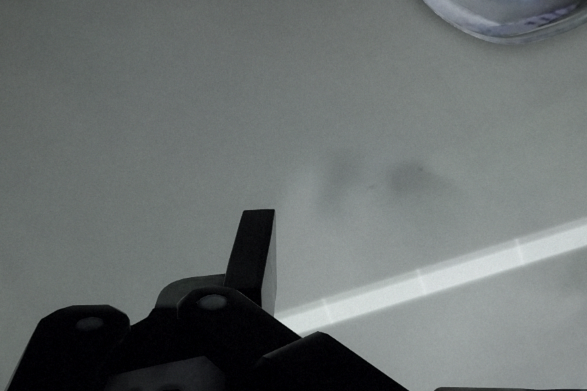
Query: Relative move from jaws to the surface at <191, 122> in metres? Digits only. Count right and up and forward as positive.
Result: (-0.08, 0.00, 0.09)
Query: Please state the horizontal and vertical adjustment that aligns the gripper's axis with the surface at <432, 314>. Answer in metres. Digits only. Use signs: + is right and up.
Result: (0.01, -0.08)
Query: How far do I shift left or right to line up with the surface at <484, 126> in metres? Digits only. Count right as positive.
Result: 0.03
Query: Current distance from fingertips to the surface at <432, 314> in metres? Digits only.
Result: 0.12
